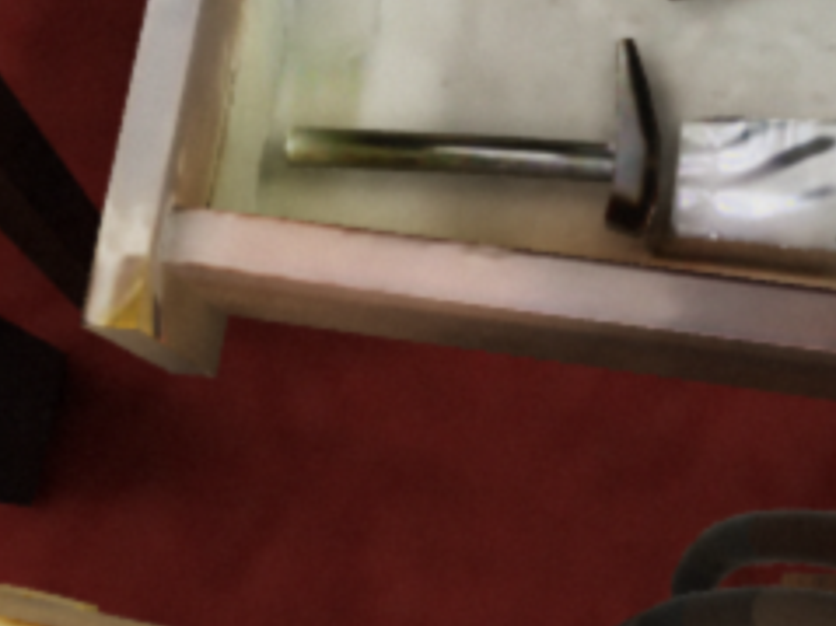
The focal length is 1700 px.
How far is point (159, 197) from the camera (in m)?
0.470
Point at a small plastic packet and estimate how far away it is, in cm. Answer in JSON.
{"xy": [813, 208], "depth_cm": 54.3}
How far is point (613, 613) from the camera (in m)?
1.216
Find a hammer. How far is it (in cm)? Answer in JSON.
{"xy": [624, 201], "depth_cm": 53.7}
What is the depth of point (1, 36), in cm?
132.7
